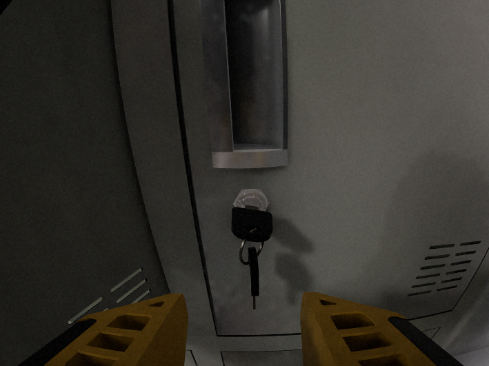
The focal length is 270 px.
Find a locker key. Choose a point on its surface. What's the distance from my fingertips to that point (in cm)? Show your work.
Where the fingertips would meet: at (243, 302), depth ≈ 9.5 cm
Locker key: at (261, 229), depth ≈ 13.6 cm
Forward = object depth − fingertip depth = 13.6 − 9.5 = 4.1 cm
Right of the fingertips ≈ 1.0 cm
Down from the fingertips ≈ -2.5 cm
Total distance = √(forward² + right² + down²) = √(4.1² + 1.0² + (-2.5)²) = 4.9 cm
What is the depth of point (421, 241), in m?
0.173
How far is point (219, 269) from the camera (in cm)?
19.1
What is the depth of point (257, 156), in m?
0.140
